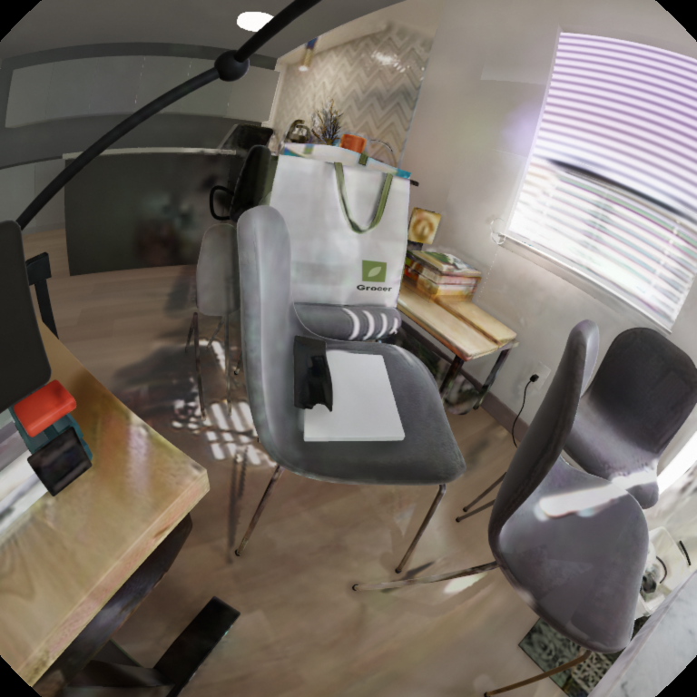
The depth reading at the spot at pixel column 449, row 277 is 1315 mm.
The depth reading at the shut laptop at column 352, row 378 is 722 mm.
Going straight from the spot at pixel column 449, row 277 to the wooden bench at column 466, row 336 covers 310 mm.
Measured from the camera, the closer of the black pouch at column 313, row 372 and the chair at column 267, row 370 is the chair.
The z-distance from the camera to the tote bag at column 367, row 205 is 876 mm.
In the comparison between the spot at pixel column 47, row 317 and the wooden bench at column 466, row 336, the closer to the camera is the spot at pixel column 47, row 317.
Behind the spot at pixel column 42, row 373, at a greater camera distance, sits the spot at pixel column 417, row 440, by 505 mm.
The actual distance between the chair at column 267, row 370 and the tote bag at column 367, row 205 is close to 582 mm.
